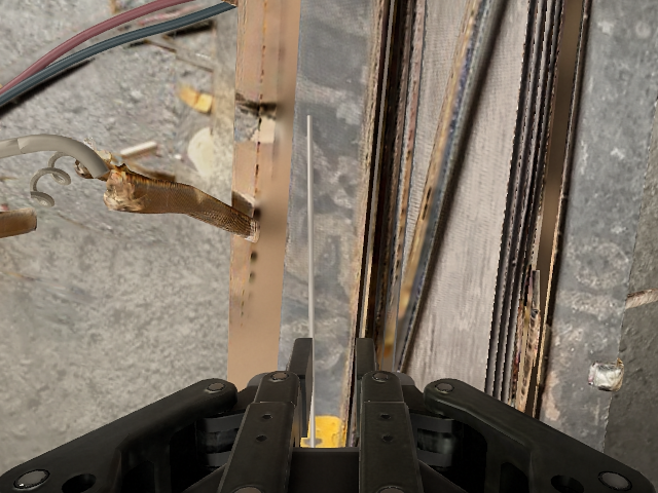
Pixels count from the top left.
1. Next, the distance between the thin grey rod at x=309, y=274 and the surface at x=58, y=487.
about 151 millimetres
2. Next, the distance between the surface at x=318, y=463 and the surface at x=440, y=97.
about 174 millimetres
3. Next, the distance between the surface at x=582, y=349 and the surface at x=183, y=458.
about 205 millimetres
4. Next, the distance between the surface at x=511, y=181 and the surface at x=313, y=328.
about 125 millimetres
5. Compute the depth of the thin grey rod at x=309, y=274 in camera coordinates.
about 230 millimetres
